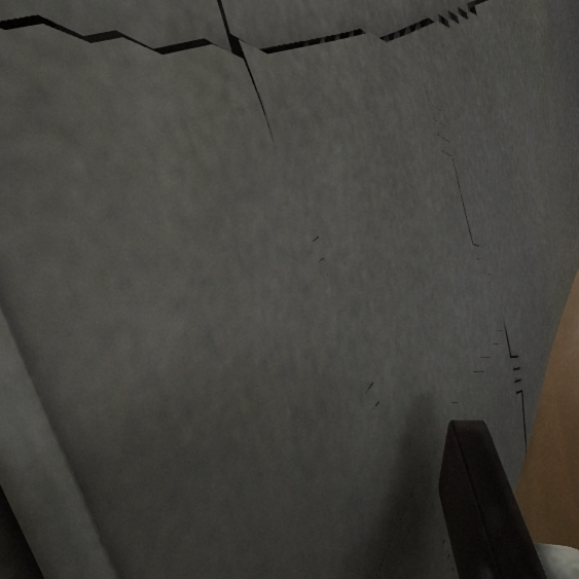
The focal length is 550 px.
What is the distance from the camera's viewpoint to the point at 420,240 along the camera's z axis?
13.3cm

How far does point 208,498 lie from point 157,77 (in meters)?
0.057

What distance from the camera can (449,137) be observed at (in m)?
0.153

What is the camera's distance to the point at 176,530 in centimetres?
6.8

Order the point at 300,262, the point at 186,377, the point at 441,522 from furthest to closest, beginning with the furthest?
the point at 441,522 > the point at 300,262 > the point at 186,377

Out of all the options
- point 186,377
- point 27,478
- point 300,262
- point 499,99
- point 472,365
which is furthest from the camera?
point 499,99

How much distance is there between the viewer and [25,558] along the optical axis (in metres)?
0.063

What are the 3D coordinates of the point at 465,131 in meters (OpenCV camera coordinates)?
(0.053, -0.048, 0.163)

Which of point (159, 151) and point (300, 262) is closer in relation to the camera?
point (159, 151)

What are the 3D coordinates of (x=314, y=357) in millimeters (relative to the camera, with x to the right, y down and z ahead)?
(4, 12, 99)

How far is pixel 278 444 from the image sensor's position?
0.087 m

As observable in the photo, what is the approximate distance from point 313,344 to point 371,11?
8.4 centimetres

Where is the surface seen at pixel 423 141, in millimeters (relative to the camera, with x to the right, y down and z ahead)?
(34, -38, 139)

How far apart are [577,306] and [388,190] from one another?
436 millimetres

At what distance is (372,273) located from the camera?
11.6cm

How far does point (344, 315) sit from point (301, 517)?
0.038 meters

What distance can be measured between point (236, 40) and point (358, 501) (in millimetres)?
88

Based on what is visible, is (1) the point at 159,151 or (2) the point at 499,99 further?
(2) the point at 499,99

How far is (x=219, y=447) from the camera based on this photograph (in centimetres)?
7.6

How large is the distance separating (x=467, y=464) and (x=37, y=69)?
9.0cm

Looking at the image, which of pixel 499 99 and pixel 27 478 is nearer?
pixel 27 478

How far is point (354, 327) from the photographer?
4.34 inches

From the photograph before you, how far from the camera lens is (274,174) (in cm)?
9.4
